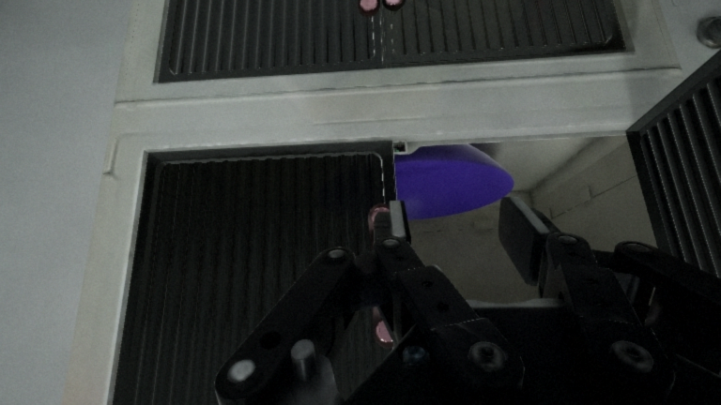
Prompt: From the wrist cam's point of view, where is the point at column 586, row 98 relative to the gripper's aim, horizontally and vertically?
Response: 130 mm to the right, 38 mm up.

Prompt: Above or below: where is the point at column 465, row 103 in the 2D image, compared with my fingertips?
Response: Above.

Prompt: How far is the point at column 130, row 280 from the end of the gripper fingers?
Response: 234 mm.

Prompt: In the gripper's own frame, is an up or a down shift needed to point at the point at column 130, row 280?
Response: Down.

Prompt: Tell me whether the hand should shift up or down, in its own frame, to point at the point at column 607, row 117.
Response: Up.

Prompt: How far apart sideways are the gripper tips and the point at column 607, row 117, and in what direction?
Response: 143 mm to the right.

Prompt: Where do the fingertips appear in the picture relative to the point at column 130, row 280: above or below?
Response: Above.

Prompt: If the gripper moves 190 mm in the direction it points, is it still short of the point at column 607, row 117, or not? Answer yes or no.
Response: No.

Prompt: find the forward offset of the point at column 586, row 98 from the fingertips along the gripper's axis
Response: 138 mm.

